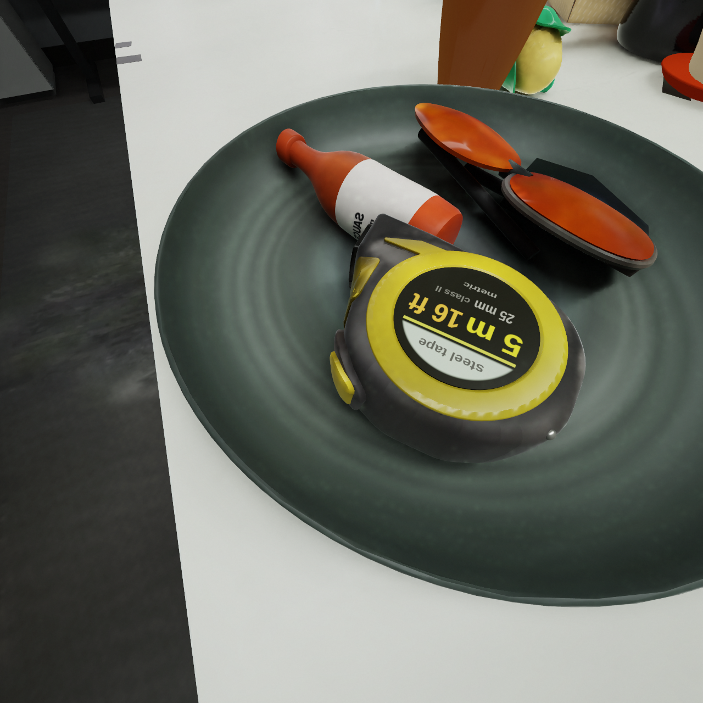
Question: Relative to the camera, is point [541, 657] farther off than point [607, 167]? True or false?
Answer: false

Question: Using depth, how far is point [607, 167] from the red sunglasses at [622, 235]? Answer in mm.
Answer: about 78 mm

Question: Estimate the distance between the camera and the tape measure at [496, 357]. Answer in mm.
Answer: about 74 mm

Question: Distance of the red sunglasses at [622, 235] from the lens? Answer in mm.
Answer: about 115 mm

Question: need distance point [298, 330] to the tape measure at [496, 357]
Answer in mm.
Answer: about 81 mm

